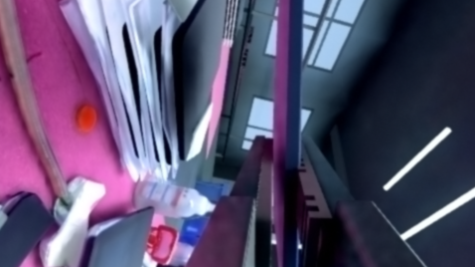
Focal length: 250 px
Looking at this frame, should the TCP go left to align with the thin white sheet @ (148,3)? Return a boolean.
True

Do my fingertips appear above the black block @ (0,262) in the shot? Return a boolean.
True

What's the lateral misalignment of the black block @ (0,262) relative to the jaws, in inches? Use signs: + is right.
-6.9

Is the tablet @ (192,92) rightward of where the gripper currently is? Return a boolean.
False

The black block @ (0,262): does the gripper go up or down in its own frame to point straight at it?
down

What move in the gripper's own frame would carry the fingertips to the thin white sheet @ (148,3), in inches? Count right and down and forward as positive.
(-3.8, -2.9, 4.5)

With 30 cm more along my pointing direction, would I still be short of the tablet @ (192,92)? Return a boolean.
False

